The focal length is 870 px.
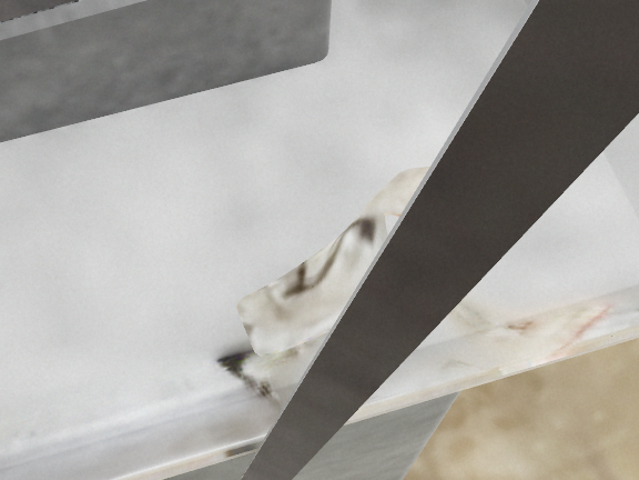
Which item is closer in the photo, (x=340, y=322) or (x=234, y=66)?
(x=340, y=322)

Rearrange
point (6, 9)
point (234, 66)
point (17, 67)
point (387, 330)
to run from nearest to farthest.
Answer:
point (387, 330) → point (6, 9) → point (17, 67) → point (234, 66)

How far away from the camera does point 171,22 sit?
50.2 cm

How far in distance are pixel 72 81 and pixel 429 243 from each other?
404 millimetres

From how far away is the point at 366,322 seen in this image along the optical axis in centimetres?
21.2

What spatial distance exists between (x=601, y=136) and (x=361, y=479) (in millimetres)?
1021

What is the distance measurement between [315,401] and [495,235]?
5.48 inches

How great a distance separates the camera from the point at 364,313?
209 mm

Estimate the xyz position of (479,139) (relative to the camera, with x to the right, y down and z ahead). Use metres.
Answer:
(0.025, -0.016, 0.137)

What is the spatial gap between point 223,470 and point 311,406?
1.788 ft

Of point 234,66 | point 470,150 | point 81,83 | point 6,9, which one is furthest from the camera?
point 234,66

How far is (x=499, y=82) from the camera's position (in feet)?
0.408

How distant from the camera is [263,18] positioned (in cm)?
52.7

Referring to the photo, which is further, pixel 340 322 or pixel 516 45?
pixel 340 322

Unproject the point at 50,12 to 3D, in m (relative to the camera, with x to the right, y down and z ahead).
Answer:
(-0.146, -0.123, 0.470)

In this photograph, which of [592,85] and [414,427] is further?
[414,427]

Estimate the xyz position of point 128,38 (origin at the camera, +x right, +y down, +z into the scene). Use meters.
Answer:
(-0.111, -0.117, 0.502)

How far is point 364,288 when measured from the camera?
198 mm

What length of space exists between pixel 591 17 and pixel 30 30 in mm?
419

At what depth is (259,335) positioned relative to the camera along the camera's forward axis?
0.435 meters

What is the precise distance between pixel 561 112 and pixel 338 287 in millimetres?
318

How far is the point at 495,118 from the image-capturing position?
0.131 m

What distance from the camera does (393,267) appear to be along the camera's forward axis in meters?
0.183
